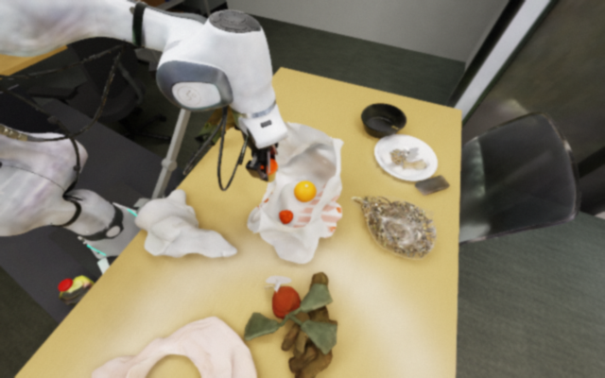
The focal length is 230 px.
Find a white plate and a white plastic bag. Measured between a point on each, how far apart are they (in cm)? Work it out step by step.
White plate: at (418, 161), depth ≈ 86.7 cm
White plastic bag: at (300, 235), depth ≈ 64.7 cm
Difference in the image plane ≈ 49.6 cm
Depth difference = 86.7 - 64.7 = 22.0 cm
Straight-line distance = √(difference in the image plane² + depth difference²) = √(49.6² + 22.0²) = 54.3 cm
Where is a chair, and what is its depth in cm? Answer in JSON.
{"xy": [503, 195], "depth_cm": 80.1}
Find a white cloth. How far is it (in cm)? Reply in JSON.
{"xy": [165, 235], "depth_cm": 61.4}
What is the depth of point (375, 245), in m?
0.698
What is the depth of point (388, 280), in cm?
64.3
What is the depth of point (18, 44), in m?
0.292
